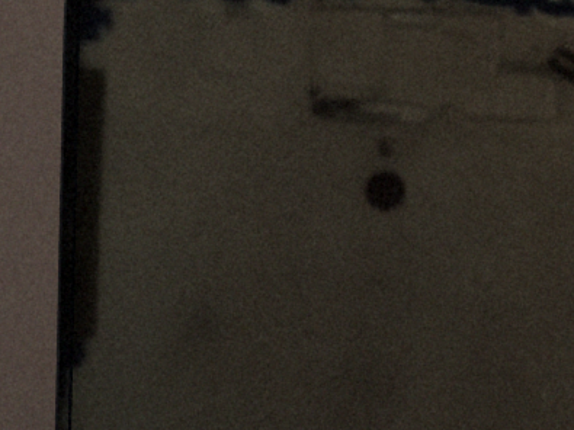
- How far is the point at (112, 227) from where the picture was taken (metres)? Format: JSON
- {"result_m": 0.122}
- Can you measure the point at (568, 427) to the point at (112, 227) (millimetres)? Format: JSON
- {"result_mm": 60}
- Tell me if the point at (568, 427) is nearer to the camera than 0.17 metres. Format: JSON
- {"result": true}
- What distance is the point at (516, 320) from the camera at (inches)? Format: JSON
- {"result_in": 5.0}
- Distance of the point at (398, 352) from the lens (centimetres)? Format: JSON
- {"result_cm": 12.4}
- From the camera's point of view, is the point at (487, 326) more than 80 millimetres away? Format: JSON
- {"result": true}
